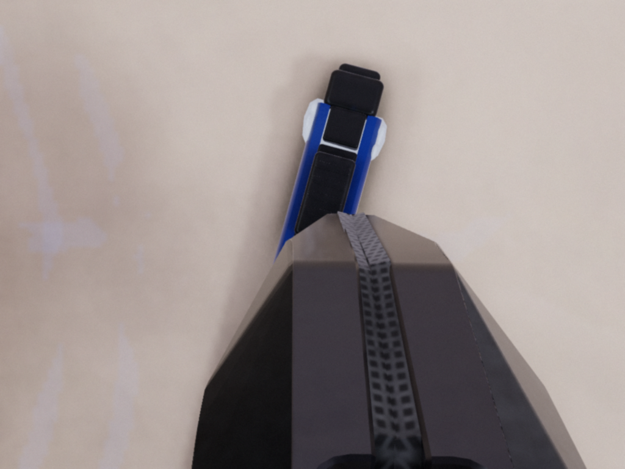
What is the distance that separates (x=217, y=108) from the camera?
0.498ft

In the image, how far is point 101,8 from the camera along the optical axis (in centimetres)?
15.3

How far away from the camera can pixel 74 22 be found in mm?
153

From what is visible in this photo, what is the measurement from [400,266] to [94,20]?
0.353 feet

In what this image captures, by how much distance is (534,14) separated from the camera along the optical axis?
6.06 inches

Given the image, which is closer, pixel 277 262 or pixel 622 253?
pixel 277 262

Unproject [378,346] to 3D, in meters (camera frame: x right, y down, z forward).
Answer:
(0.006, 0.011, 0.066)

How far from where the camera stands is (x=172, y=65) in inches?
5.99

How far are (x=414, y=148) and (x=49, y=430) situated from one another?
9.7cm

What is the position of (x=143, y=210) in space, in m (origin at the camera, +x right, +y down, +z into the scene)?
(-0.036, -0.005, 0.150)

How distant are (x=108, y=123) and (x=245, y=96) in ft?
0.097

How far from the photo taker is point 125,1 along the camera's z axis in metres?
0.153

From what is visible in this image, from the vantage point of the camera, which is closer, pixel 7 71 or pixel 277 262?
pixel 277 262

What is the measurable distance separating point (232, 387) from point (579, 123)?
115mm

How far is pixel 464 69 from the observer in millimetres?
153

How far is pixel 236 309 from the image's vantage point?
0.149m
